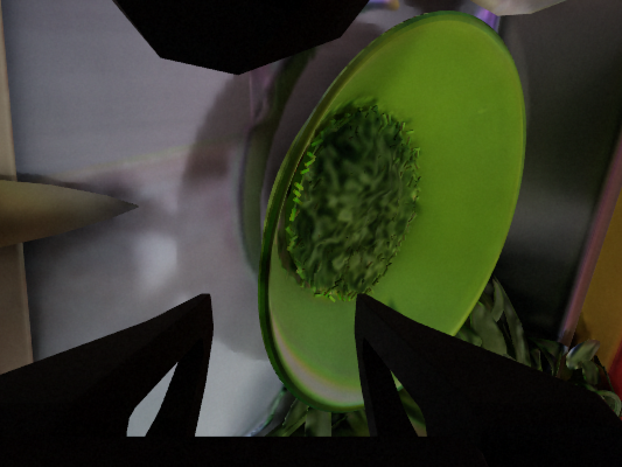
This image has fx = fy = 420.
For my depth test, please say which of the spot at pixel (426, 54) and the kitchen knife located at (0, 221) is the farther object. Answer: The spot at pixel (426, 54).
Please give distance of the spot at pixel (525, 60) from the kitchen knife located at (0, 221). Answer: 29.8cm.
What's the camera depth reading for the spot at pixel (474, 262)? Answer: 25.9cm.
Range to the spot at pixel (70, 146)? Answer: 13.6cm.
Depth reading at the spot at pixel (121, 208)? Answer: 13.6cm.
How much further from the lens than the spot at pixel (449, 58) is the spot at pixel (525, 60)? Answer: 8.6cm.
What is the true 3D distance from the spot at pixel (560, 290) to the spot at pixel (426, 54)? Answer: 20.4cm.
